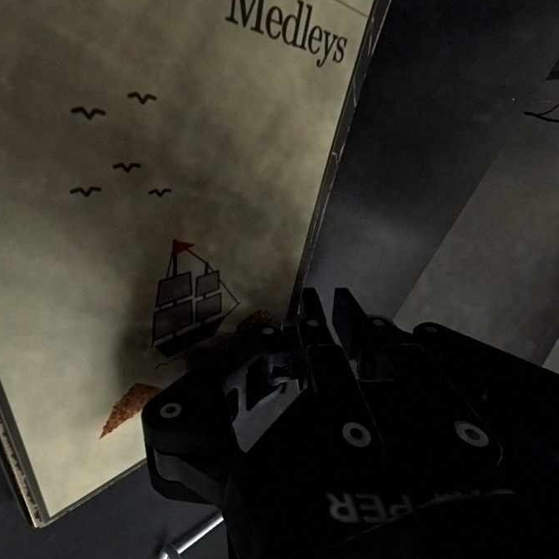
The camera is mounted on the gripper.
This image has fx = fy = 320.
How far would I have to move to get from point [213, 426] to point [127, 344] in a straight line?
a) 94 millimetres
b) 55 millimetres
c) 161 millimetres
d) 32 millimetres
d
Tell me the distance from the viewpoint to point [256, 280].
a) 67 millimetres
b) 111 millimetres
b
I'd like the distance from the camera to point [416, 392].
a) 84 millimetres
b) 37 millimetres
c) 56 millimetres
a
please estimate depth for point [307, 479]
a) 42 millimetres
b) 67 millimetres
b
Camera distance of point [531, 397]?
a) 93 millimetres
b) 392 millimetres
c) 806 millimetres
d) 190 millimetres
a
